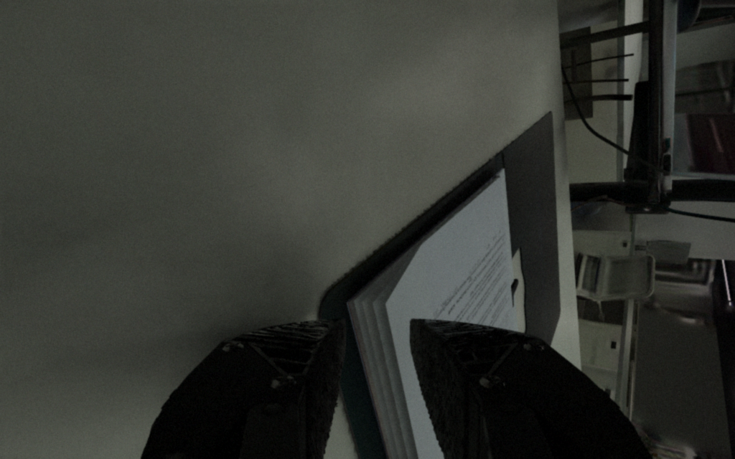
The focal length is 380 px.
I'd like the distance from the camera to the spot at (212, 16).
About 4.5 inches

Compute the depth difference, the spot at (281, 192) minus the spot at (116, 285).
About 1.7 inches

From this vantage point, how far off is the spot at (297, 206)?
About 5.7 inches

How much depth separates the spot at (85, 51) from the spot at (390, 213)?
About 4.3 inches

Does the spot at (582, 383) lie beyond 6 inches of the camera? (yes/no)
No

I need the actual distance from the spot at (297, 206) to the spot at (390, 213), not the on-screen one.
About 2.6 inches

